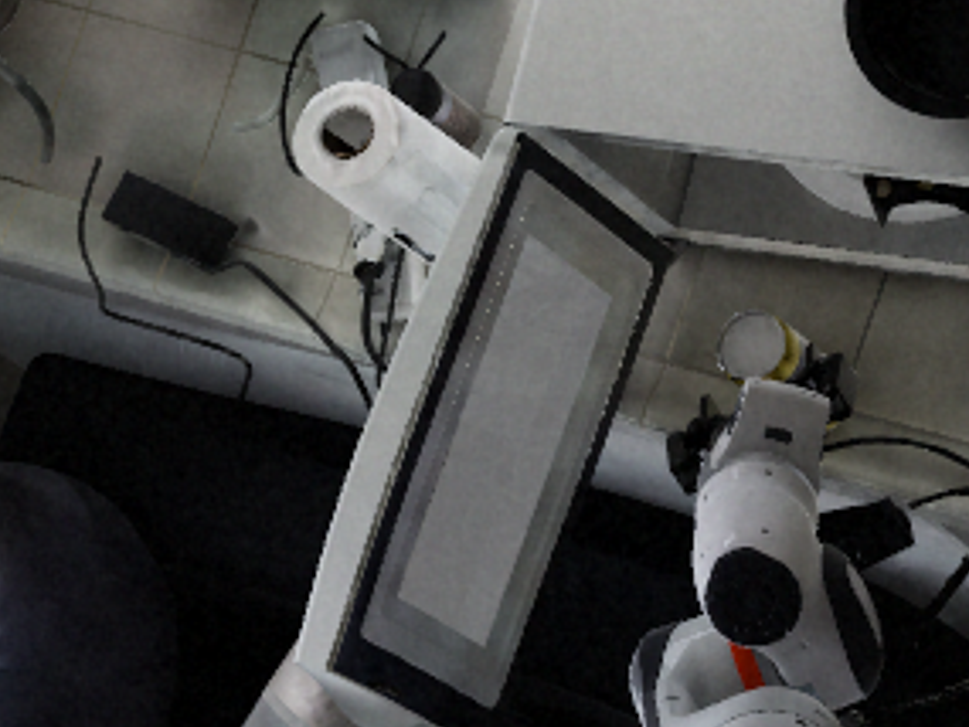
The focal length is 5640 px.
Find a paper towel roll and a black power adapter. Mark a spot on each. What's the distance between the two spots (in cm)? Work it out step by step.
Paper towel roll: pixel (385, 188), depth ~ 423.3 cm
Black power adapter: pixel (192, 222), depth ~ 456.6 cm
Gap across the image ~ 17.7 cm
Depth gap = 456.6 - 423.3 = 33.3 cm
Distance = sqrt(gap across the image**2 + depth gap**2) = sqrt(17.7**2 + 33.3**2) = 37.7 cm
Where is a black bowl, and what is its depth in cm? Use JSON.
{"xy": [953, 1], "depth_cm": 404.7}
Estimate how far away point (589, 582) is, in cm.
470.7
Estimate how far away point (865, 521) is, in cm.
407.2
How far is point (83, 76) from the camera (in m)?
4.691
